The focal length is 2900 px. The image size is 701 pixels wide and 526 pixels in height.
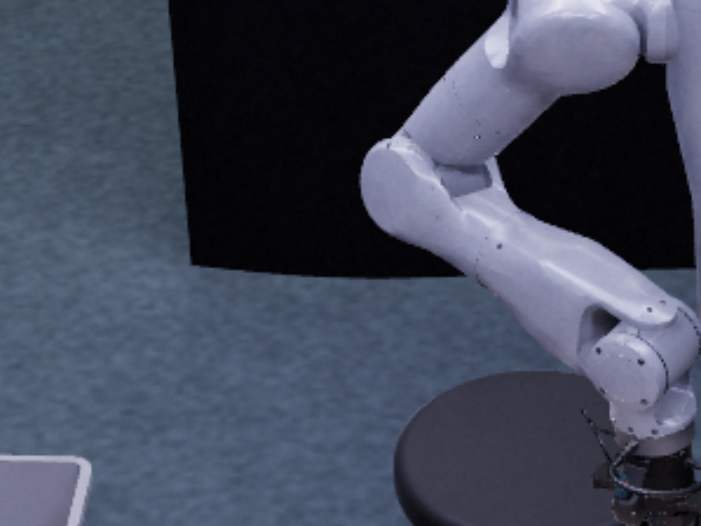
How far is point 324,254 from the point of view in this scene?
177.56 inches

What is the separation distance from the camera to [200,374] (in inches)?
170.75

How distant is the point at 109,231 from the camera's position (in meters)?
4.665

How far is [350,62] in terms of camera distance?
4305 mm

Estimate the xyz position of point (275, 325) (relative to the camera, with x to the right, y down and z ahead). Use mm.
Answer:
(-115, 95, 4433)

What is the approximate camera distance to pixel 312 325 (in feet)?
14.532

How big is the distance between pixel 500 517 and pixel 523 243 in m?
0.669

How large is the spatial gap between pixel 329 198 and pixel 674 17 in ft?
6.042

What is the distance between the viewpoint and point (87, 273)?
4569 mm

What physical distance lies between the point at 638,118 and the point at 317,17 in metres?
0.506

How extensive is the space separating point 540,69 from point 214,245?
191.5 cm

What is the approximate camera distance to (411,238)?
112.81 inches

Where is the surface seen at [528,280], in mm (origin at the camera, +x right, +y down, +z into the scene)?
(169, 17, 2762)

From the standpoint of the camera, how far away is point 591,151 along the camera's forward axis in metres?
4.389

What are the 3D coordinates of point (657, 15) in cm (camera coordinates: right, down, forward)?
(27.8, -22.4, 264.2)

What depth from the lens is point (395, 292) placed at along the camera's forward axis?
4492 millimetres
